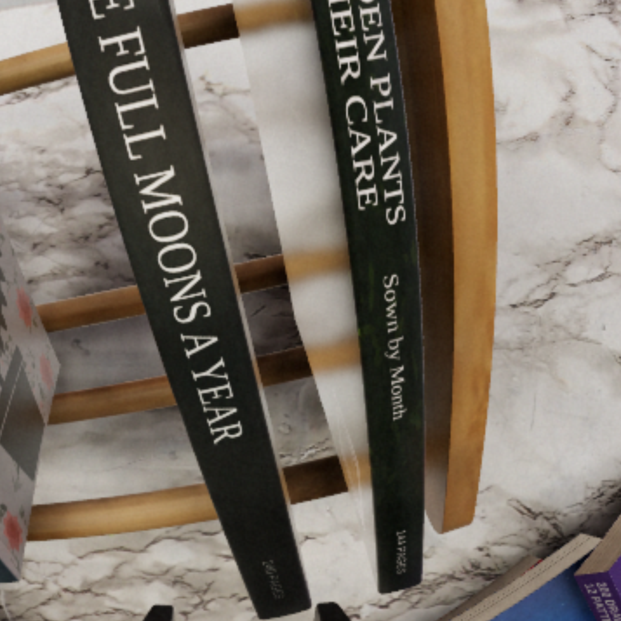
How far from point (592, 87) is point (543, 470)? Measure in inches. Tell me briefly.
The real-world distance between point (543, 470) and point (592, 87) is approximately 9.9 inches.
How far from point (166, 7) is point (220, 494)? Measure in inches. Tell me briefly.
The real-world distance between point (220, 494) and point (166, 7) is approximately 3.9 inches.
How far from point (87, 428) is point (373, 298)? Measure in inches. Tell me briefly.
The real-world distance between point (373, 298) and point (87, 428) is approximately 9.5 inches.
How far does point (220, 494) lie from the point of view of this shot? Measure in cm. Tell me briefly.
In camera coordinates, point (220, 494) has a depth of 12.5 centimetres.
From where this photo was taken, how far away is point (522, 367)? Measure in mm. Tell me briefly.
Point (522, 367) is at a depth of 316 millimetres.
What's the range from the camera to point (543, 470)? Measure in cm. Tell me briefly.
The depth of point (543, 470) is 30.6 centimetres.
